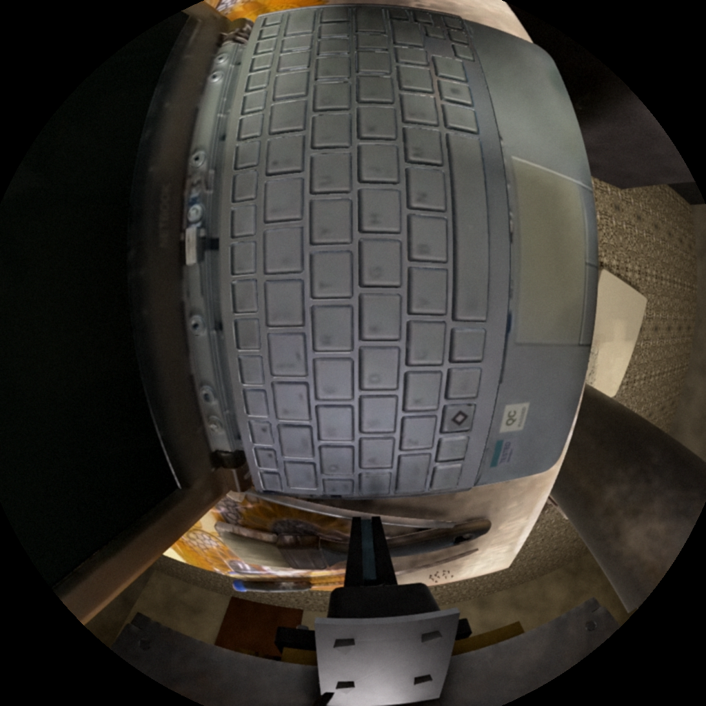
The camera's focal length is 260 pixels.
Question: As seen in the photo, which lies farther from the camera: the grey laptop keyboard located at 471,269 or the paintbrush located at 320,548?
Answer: The paintbrush, I'd say.

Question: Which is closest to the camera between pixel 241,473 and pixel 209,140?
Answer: Pixel 209,140, it seems.

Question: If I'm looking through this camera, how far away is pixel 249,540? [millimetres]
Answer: Pixel 249,540 sits about 149 mm away.

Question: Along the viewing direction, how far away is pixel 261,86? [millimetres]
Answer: Close to 65 mm.

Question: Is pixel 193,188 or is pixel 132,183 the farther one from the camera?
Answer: Farther: pixel 193,188

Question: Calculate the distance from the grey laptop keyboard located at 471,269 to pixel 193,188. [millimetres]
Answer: 114 mm

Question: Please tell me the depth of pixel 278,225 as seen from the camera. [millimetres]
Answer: Pixel 278,225 sits about 83 mm away.

